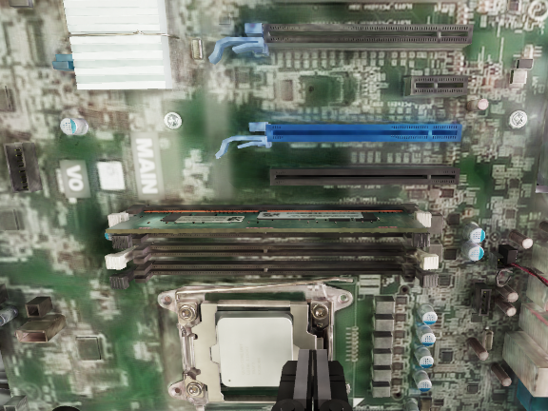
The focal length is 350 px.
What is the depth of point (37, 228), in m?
0.178
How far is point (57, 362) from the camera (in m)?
0.196
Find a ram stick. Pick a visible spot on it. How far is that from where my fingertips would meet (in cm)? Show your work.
Where the fingertips would meet: pixel (312, 375), depth ≈ 16.4 cm
Ram stick: pixel (221, 218), depth ≈ 15.6 cm
Ahead = object depth - fingertip depth = 15.6 - 16.4 = -0.8 cm
Right of the fingertips ≈ -4.1 cm
Down from the fingertips ≈ -7.4 cm
Straight-line distance = √(ahead² + right² + down²) = √((-0.8)² + (-4.1)² + (-7.4)²) = 8.5 cm
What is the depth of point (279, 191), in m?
0.174
